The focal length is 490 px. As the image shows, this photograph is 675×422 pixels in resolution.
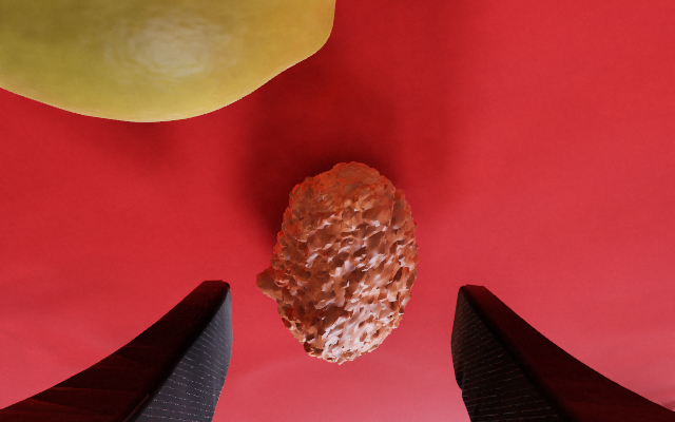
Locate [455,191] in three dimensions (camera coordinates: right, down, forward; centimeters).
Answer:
(3.0, -0.5, 12.7)

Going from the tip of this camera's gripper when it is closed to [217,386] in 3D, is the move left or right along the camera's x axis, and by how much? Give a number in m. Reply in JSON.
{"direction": "left", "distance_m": 0.030}

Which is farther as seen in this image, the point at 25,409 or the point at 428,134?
the point at 428,134

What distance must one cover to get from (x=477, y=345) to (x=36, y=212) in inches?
4.93

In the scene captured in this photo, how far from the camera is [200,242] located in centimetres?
14.7

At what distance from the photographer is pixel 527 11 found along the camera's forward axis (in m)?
0.10

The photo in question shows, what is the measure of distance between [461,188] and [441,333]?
0.231 ft

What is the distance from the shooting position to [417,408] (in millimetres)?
221

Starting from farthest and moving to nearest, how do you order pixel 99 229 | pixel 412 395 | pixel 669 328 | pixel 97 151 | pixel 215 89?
1. pixel 412 395
2. pixel 669 328
3. pixel 99 229
4. pixel 97 151
5. pixel 215 89

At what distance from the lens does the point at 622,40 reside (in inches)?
3.85

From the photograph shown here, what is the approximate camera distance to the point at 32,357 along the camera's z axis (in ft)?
0.67

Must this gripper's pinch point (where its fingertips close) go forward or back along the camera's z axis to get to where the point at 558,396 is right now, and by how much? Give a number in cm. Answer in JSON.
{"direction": "back", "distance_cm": 4.9}

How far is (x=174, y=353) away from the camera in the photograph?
90mm

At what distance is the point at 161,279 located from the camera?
0.16 meters

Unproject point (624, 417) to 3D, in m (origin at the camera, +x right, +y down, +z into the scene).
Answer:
(0.042, 0.030, 0.072)

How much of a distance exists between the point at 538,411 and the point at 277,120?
3.15 inches

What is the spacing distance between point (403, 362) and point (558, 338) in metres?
0.06

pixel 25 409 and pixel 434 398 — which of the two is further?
pixel 434 398

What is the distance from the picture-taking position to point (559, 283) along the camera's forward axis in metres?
0.15

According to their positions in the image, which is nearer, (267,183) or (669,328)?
(267,183)

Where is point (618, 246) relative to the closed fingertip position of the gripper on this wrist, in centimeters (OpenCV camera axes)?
(7.8, -1.7, 1.1)

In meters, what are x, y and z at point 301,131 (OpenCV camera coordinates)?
(-0.009, -0.019, 0.118)

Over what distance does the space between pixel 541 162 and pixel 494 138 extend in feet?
0.05

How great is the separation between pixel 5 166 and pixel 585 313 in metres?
0.18

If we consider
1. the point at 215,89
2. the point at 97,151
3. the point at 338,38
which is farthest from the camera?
the point at 97,151

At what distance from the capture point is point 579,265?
0.478 feet

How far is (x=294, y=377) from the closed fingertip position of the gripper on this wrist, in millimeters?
91
